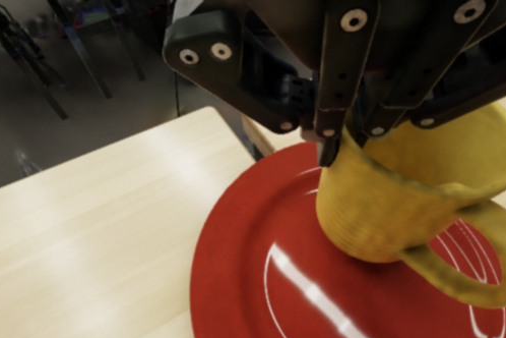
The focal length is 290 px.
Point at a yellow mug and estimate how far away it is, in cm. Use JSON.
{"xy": [420, 201], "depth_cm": 12.3}
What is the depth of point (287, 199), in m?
0.267
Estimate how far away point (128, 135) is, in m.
1.646
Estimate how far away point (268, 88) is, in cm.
12.5
